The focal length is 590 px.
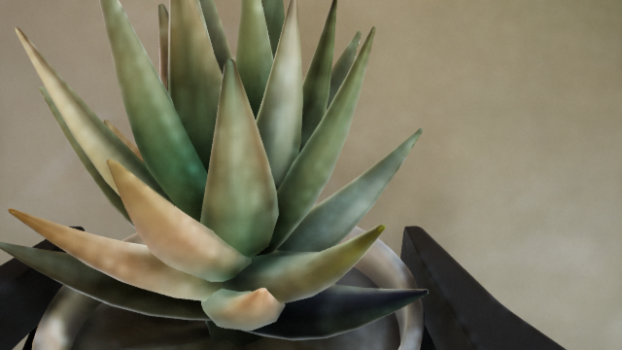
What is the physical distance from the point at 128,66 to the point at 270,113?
0.018m

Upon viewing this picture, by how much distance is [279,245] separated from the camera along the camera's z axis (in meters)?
0.087

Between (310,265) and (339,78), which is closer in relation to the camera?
(310,265)

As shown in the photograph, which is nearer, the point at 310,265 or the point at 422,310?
the point at 310,265

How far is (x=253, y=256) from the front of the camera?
8.4 cm

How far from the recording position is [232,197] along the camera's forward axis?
69 millimetres

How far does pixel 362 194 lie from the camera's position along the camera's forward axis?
0.278ft

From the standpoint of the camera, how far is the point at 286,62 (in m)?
0.072

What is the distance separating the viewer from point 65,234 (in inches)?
2.71

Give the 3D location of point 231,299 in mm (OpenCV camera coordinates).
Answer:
(-10, 15, 73)

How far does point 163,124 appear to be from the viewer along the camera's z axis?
7.2 centimetres

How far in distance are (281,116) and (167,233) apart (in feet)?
0.067

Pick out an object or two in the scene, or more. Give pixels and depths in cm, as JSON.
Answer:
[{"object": "small potted succulent", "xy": [199, 251], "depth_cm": 7.0}]

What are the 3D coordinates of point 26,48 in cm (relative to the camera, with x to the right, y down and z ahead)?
(-3.3, -1.5, 6.8)

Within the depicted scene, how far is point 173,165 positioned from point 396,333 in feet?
0.152

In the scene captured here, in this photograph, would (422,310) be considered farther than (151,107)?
Yes

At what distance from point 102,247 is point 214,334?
29 millimetres

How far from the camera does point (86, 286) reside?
8.5 cm
